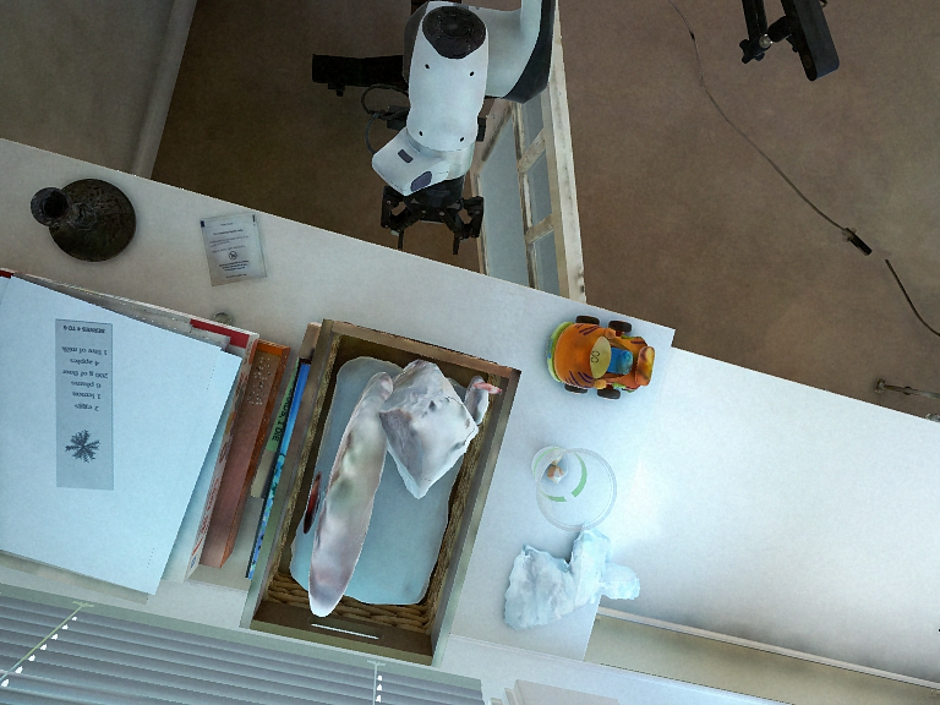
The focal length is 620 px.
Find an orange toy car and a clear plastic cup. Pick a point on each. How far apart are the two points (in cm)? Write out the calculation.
Orange toy car: pixel (584, 354), depth ~ 73.1 cm
Clear plastic cup: pixel (581, 491), depth ~ 75.0 cm
Offset across the image ~ 16.5 cm
Depth offset = 75.0 - 73.1 = 1.9 cm
Distance = sqrt(offset across the image**2 + depth offset**2) = sqrt(16.5**2 + 1.9**2) = 16.6 cm
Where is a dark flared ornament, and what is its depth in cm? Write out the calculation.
Pixel: (102, 213)
Opposite edges: (57, 244), (115, 186)
Span in pixels = sqrt((115 - 57)**2 + (244 - 186)**2) = 82 px
True span ~ 9.4 cm
Distance from the camera = focal length * true span / span in pixels = 620 * 9.4 / 82 = 71.1 cm
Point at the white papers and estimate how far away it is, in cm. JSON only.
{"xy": [43, 481], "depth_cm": 61.3}
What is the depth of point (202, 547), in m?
0.69
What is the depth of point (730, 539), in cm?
104.9
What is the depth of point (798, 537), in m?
1.06
